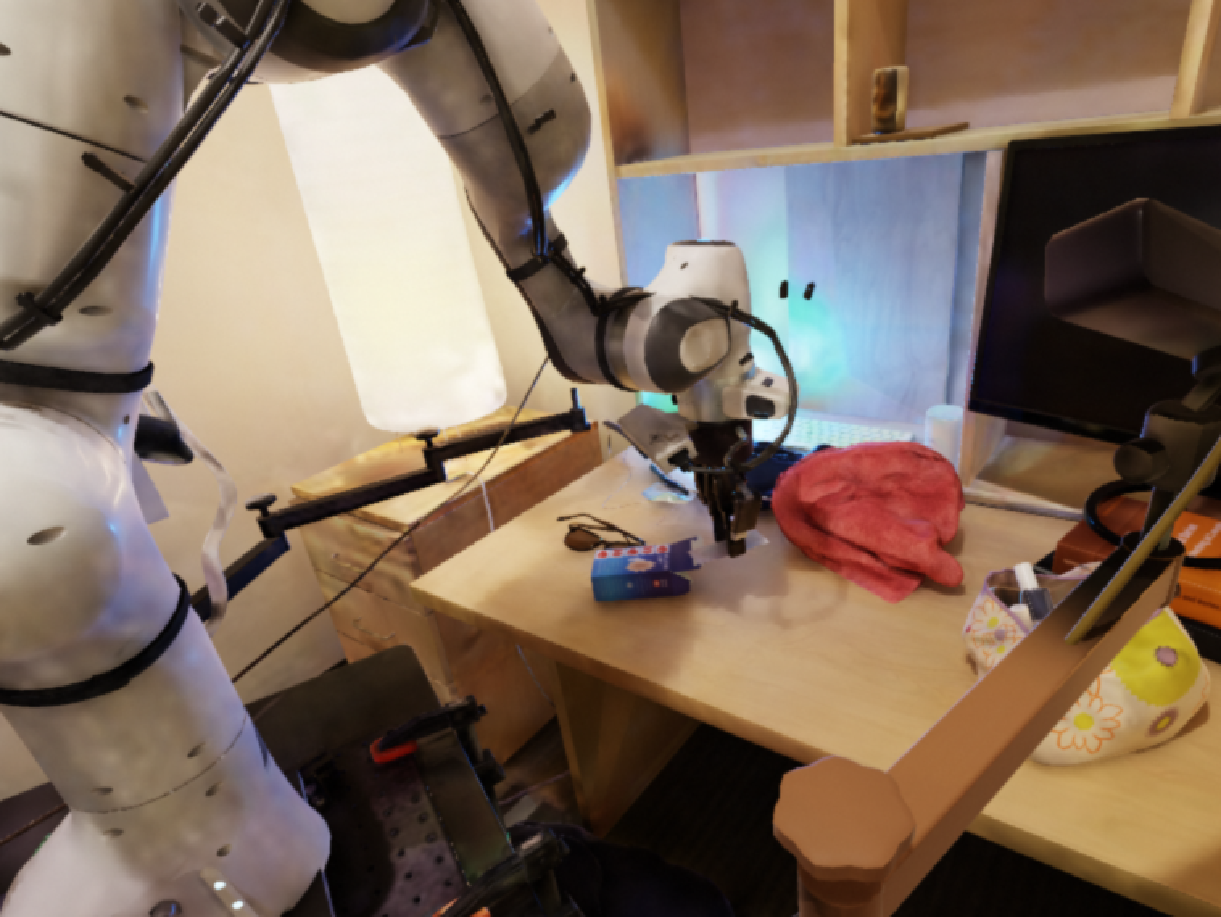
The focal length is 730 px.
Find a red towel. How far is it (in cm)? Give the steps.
Pixel: (888, 531)
Opposite edges: (776, 522), (958, 522)
Size in the image = 958 − 776 = 182 px
Real size ≈ 23.1 cm
Depth = focal length × real size ÷ size in the image = 730 × 23.1 ÷ 182 = 92.7 cm
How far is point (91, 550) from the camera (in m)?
0.341
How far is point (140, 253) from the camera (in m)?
0.381
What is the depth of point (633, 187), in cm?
123.9
